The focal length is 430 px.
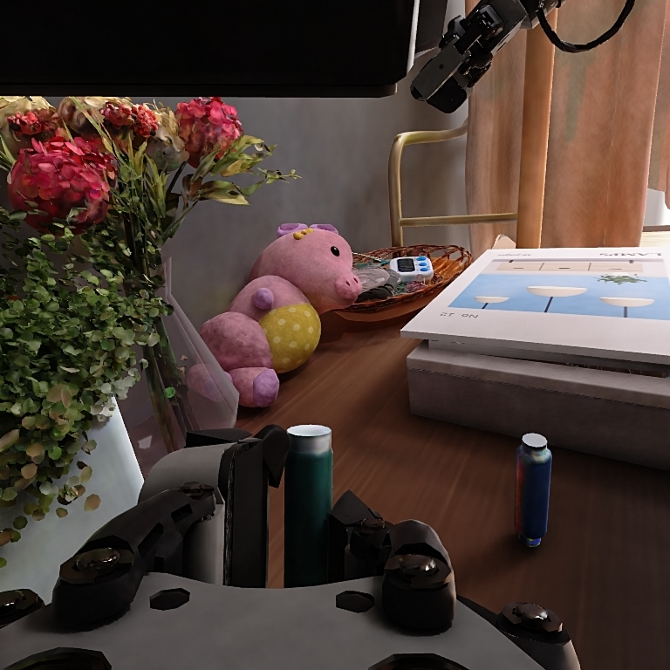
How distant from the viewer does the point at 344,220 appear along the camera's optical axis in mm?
663

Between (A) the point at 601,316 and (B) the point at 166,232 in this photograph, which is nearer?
(B) the point at 166,232

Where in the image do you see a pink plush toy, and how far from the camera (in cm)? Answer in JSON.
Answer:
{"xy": [256, 324], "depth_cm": 38.6}

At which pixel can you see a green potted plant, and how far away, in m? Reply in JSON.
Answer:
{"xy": [43, 523], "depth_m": 0.197}

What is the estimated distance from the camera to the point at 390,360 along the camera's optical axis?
0.435m

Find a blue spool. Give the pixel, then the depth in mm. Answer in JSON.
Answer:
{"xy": [531, 453], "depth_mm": 196}

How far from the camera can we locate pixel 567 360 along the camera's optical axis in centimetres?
28.3

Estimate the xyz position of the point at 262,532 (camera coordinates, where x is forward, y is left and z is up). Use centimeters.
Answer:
(11.9, 2.0, -5.5)

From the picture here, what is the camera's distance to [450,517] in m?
0.241

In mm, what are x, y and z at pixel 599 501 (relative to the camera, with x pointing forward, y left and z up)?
(238, -148, -93)

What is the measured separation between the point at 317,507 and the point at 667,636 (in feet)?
0.527

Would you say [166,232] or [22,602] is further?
[166,232]

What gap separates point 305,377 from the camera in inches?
16.77

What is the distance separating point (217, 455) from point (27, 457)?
0.093m

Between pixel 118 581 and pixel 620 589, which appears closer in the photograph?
pixel 118 581

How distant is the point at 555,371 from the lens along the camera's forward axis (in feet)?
0.905

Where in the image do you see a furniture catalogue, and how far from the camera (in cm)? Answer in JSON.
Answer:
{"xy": [505, 302], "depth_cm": 36.5}

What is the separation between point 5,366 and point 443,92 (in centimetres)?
50.2

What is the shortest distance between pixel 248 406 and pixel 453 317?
0.196 metres

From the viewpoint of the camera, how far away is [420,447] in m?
0.301

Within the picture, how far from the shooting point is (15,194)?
0.203m
